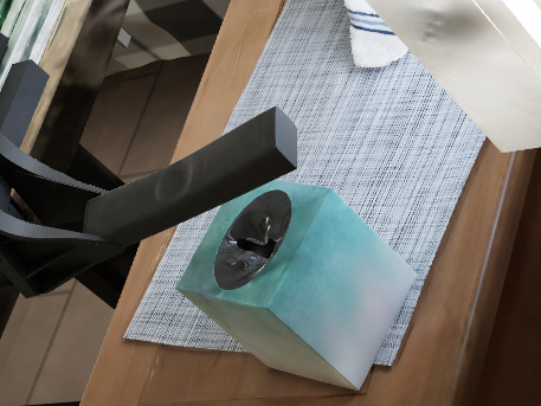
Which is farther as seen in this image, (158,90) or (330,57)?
(158,90)

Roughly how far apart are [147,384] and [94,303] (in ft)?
3.97

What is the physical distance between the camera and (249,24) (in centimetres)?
171.5

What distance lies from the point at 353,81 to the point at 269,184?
0.26 metres

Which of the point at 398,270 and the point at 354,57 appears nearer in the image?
the point at 398,270

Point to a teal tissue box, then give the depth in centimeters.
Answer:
(295, 283), 125.8 centimeters

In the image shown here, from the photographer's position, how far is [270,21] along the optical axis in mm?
1694

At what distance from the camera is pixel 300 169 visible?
1526 millimetres

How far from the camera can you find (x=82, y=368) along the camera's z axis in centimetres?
260.2

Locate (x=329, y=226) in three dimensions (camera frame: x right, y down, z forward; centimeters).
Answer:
(4.6, 1.8, 127.6)

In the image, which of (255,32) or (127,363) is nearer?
(127,363)

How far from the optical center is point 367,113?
1.51 meters

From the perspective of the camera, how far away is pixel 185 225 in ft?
5.19

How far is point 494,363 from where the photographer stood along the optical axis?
1376 millimetres

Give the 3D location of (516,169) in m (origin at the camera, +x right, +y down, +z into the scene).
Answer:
(0.202, -0.027, 1.363)

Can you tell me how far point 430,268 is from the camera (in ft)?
4.43

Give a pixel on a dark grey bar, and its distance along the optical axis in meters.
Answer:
(178,198), 1.247 meters

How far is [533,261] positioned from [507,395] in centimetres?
12.8

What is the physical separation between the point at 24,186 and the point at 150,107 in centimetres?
161.2
